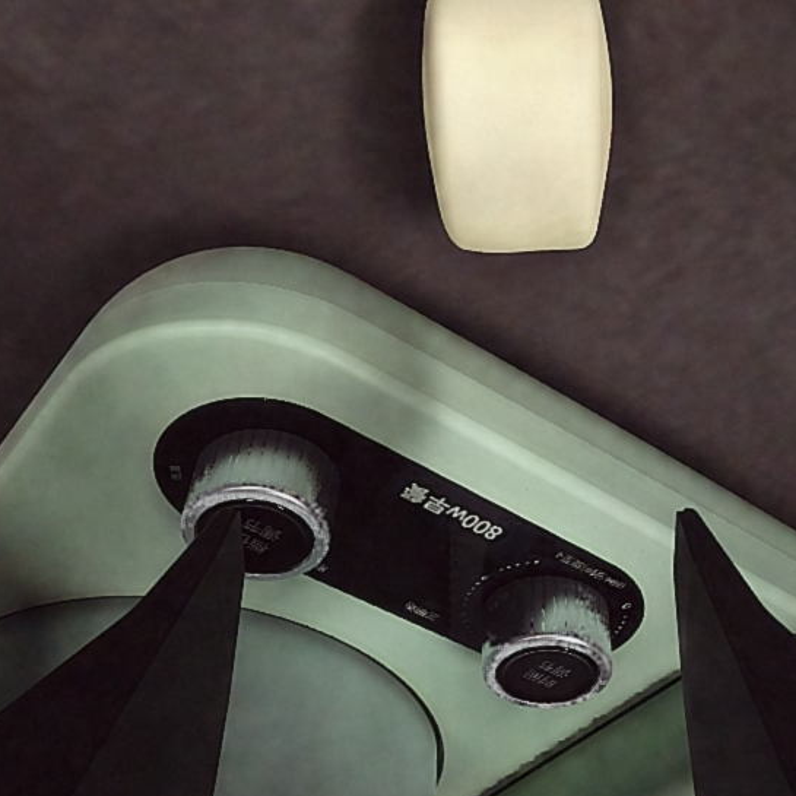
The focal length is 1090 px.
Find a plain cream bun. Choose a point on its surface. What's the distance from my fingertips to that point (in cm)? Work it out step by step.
Where the fingertips would meet: at (458, 542), depth: about 17.0 cm
Plain cream bun: at (549, 132), depth: about 21.1 cm
Ahead = object depth - fingertip depth = 21.1 - 17.0 = 4.1 cm
Right of the fingertips: about 1.6 cm
Down from the fingertips: about -7.1 cm
Total distance = sqrt(ahead^2 + right^2 + down^2) = sqrt(4.1^2 + 1.6^2 + (-7.1)^2) = 8.4 cm
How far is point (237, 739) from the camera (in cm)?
26.1
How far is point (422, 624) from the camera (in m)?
0.29
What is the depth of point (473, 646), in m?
0.30
